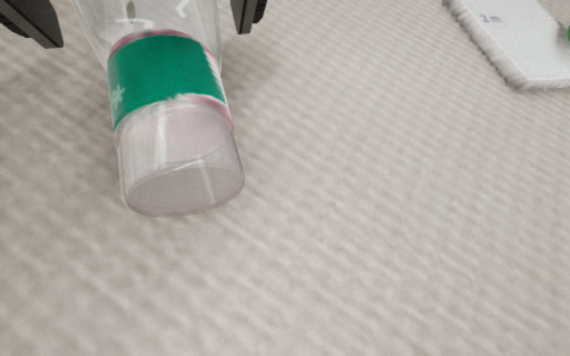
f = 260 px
Input: For point (491, 12) and point (176, 96), which is farther from the camera?
Output: point (491, 12)
Input: Give me the range from the camera to point (207, 50).
Output: 107 mm
Input: From where this photo was taken, how far away is point (552, 86)?
Output: 195 mm
Input: Does point (179, 81) lie beyond 40 mm of the camera?
Output: yes
Input: How far is point (199, 60) from where the picture was taken?
Output: 97 mm
Input: Camera distance of point (139, 101)?
Output: 82 mm
